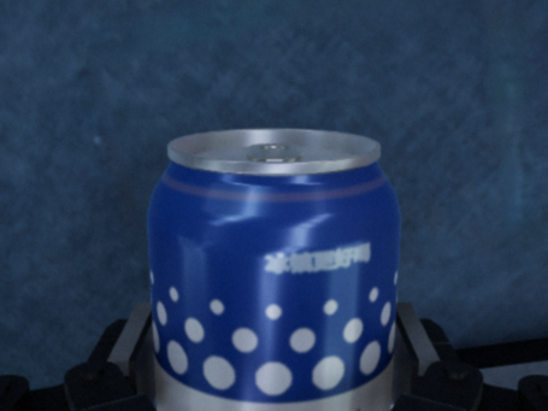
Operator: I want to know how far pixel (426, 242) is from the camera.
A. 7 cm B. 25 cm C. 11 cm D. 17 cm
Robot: B. 25 cm
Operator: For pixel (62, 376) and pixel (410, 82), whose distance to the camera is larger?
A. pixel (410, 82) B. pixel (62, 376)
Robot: B. pixel (62, 376)
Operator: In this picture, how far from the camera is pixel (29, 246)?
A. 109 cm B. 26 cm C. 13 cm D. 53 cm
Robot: B. 26 cm
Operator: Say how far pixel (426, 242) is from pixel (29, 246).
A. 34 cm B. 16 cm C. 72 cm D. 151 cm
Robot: B. 16 cm
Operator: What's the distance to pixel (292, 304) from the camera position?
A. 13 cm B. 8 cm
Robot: A. 13 cm
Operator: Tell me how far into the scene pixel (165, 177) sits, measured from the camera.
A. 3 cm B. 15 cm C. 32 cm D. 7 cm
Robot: B. 15 cm
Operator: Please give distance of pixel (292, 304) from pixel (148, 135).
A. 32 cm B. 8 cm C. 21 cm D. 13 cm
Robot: D. 13 cm
